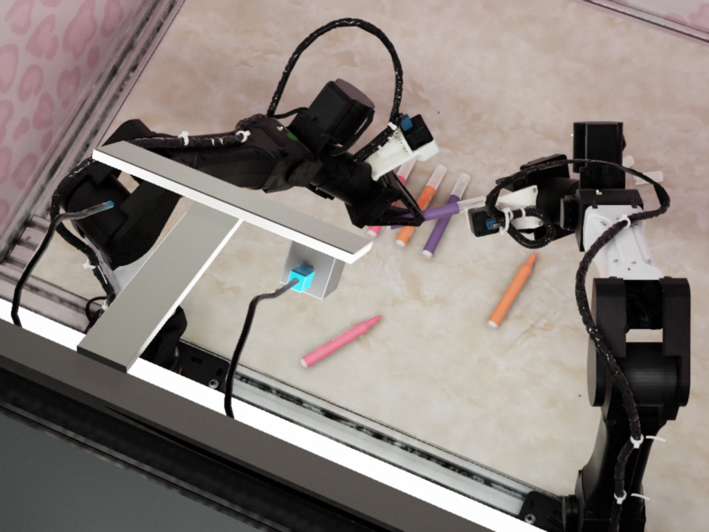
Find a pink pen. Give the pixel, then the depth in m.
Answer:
(310,360), 1.690 m

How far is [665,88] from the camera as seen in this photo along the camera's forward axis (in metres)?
1.850

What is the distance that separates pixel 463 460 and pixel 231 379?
39.53 inches

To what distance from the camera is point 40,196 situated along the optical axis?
74.23 inches

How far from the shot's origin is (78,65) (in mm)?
1906

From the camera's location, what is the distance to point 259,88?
188.3cm

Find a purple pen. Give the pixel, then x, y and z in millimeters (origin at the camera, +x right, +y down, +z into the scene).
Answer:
(426, 253), at (96, -16, 1746)

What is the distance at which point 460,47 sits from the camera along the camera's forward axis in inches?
74.61

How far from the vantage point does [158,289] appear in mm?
716

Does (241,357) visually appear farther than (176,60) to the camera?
No

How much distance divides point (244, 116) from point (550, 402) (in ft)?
1.963

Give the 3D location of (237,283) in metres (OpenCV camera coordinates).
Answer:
(-0.158, 0.024, 1.757)

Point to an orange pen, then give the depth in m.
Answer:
(498, 310), 1.706 m

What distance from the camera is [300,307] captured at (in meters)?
1.738

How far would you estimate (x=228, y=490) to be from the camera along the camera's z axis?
672mm

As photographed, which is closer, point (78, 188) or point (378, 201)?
point (78, 188)

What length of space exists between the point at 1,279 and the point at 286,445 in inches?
47.30

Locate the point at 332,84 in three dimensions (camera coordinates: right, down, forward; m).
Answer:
(-0.026, -0.214, 1.543)

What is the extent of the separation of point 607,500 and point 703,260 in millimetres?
460

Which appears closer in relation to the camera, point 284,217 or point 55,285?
point 284,217
